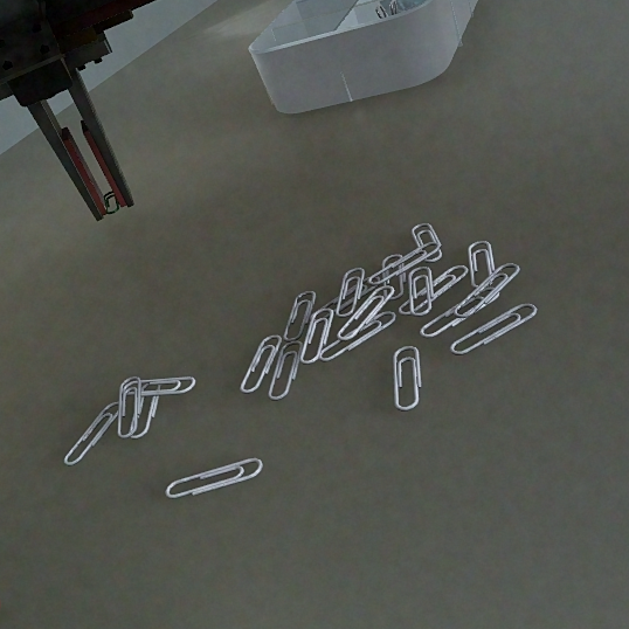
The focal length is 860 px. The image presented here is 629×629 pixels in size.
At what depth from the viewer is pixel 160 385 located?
0.296 meters

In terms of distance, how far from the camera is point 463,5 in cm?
50.2

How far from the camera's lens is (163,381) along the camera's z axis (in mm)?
293

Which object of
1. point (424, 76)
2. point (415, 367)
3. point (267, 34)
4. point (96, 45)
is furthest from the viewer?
point (267, 34)

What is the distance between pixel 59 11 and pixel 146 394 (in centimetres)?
18.3

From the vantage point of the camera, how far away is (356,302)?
293 mm

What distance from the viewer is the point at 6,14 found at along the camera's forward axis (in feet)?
1.184

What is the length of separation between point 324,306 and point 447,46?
222mm

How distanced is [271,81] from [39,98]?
0.516ft

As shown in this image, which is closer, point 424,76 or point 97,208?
point 97,208

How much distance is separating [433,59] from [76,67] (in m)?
0.183

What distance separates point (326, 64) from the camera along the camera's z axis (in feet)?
1.514

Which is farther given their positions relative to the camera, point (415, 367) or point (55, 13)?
point (55, 13)

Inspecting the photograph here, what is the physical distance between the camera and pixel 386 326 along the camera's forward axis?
279mm

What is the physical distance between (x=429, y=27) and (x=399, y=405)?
0.873 feet

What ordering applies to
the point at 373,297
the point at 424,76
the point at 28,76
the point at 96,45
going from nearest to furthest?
the point at 373,297 → the point at 28,76 → the point at 96,45 → the point at 424,76

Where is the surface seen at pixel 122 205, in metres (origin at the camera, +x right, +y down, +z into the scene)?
(-0.095, -0.054, 0.423)

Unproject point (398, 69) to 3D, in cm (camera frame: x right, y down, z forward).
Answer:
(4.4, -12.9, 45.2)

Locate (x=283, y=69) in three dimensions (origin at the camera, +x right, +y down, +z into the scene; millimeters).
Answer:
(-17, -134, 470)

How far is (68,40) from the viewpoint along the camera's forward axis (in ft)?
1.238

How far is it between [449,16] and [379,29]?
2.00 inches

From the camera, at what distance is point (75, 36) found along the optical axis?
37.8cm
